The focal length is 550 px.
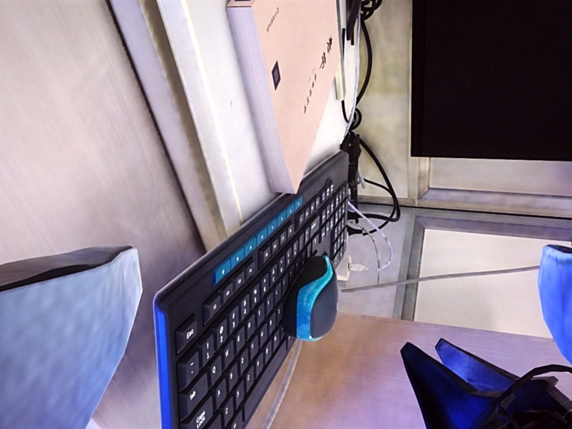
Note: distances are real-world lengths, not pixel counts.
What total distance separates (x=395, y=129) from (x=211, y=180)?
1.811ft

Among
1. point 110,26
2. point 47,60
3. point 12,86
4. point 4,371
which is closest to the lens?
point 4,371

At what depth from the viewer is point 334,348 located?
0.679 metres

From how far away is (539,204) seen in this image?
2.989ft

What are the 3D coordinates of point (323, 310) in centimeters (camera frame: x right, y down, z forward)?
(3.1, 7.9, 45.3)

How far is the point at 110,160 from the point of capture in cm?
34.1

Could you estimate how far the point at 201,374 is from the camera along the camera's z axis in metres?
0.311

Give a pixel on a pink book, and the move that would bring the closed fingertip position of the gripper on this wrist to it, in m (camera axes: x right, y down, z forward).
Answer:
(305, 60), offset (0.005, -0.141, 0.346)

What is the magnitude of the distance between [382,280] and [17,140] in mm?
697

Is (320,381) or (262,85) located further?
(320,381)

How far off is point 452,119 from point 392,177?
0.253m

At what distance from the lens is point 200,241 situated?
0.475 m

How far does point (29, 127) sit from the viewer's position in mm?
274

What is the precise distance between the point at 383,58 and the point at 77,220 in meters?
0.588

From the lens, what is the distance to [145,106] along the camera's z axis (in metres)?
0.374

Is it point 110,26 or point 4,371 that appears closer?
point 4,371

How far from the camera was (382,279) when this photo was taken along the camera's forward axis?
2.910ft

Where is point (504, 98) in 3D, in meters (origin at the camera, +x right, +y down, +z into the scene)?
(0.265, -0.141, 0.665)
